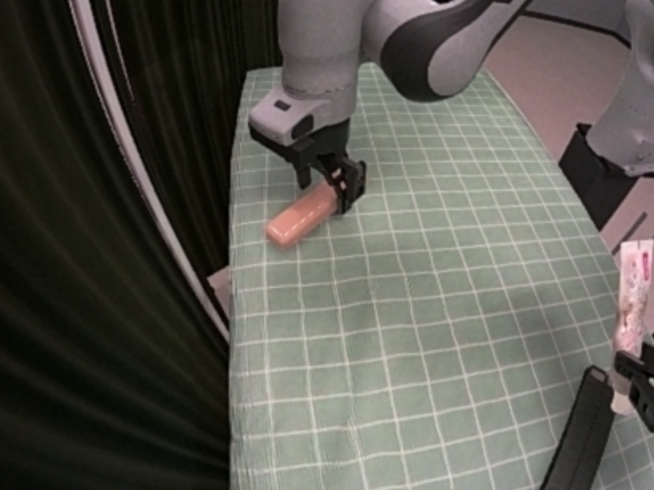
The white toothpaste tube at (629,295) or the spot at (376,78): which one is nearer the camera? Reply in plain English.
Of the white toothpaste tube at (629,295) and the spot at (376,78), the lower depth value goes to the white toothpaste tube at (629,295).
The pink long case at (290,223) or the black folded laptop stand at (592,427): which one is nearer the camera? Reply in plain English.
Of the pink long case at (290,223) and the black folded laptop stand at (592,427), the lower depth value goes to the black folded laptop stand.
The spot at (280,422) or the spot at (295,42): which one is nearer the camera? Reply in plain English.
Of the spot at (280,422) and the spot at (295,42), the lower depth value goes to the spot at (295,42).
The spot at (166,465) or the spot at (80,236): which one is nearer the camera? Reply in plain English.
Of the spot at (166,465) and the spot at (80,236), the lower depth value goes to the spot at (80,236).
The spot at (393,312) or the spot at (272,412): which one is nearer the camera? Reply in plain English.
Of the spot at (393,312) and the spot at (272,412), the lower depth value goes to the spot at (272,412).
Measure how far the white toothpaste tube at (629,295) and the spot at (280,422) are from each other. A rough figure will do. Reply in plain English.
distance from the white toothpaste tube at (629,295) to the spot at (280,422) is roughly 0.39m
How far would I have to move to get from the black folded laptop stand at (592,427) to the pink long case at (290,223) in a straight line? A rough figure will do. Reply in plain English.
From the black folded laptop stand at (592,427) to the pink long case at (290,223) it is 0.49m.
